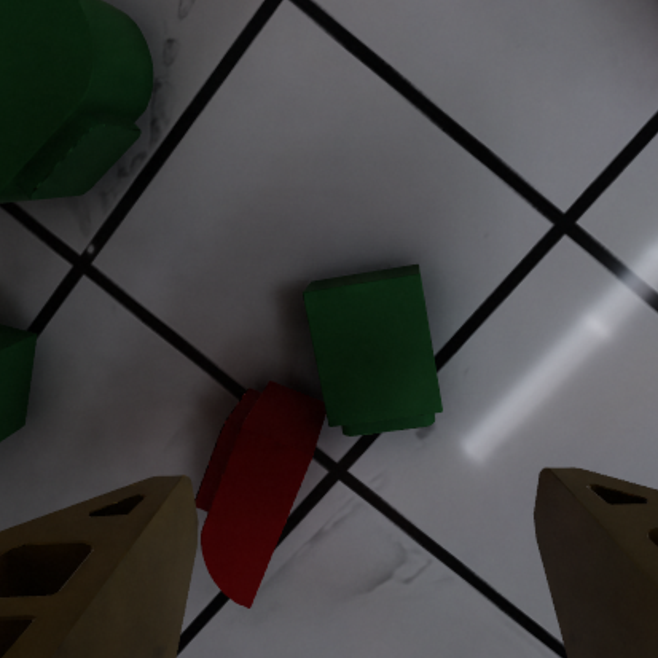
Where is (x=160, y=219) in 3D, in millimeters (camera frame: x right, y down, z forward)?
(-49, -33, 167)

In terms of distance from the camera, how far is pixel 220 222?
16.5 centimetres

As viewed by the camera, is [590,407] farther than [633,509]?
Yes

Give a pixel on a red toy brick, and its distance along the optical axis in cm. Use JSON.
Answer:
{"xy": [274, 446], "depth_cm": 14.6}

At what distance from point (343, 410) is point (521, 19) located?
0.114 m

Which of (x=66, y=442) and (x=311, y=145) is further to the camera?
(x=66, y=442)

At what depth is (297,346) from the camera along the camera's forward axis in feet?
0.566

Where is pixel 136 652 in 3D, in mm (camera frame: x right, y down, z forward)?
(-22, 37, 73)

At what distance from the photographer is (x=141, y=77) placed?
0.484 ft

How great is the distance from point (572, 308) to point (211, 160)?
11.1cm

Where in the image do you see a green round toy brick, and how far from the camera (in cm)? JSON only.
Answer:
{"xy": [62, 102], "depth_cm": 12.9}

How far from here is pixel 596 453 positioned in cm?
17.0

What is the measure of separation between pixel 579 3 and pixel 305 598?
7.65 inches

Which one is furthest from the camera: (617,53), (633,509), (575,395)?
(575,395)

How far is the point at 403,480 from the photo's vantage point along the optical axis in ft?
0.591

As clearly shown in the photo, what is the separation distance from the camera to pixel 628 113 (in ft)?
0.466

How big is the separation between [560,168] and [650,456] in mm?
89

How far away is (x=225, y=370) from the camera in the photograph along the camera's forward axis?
0.583ft

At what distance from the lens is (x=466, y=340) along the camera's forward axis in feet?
0.542
